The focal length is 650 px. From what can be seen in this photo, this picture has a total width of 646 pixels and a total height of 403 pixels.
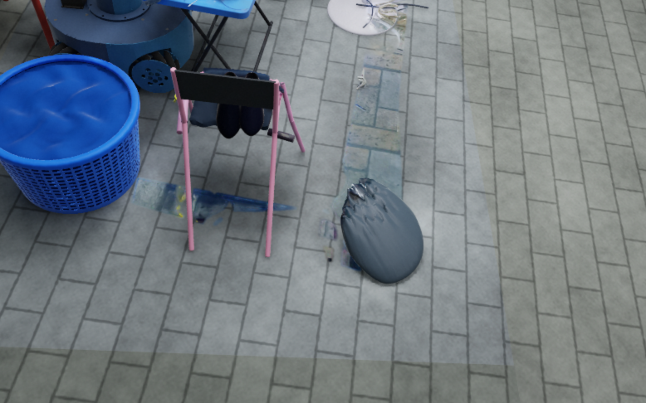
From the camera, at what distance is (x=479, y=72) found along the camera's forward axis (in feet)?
10.014

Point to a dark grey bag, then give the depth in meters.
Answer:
(381, 235), 2.352 meters

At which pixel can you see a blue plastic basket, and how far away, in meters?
(78, 160), 2.144 meters

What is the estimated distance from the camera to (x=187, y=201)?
2.316 metres

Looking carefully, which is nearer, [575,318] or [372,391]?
[372,391]

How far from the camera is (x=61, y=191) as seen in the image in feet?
7.461

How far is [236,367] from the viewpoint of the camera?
2.129 metres

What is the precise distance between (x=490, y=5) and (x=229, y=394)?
94.03 inches

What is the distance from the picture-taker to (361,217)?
2.376 metres

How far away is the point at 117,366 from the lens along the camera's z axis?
210.2 cm

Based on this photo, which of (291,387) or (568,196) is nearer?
(291,387)

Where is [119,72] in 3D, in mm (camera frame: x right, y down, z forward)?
(-733, -468, 2387)

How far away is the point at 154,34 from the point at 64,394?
1382 millimetres

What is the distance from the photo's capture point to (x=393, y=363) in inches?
85.70

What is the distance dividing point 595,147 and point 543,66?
52.3cm

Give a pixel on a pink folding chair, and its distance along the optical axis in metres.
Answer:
(204, 87), 2.046 metres

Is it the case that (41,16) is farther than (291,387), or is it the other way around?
(41,16)

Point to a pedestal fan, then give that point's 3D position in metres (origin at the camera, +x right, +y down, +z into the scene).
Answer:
(346,13), at (0.117, -0.922, 3.169)

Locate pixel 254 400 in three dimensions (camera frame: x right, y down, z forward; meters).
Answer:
(-0.212, 0.619, 2.073)

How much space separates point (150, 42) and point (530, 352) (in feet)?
6.050

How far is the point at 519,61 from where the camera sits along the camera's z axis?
3.123 metres
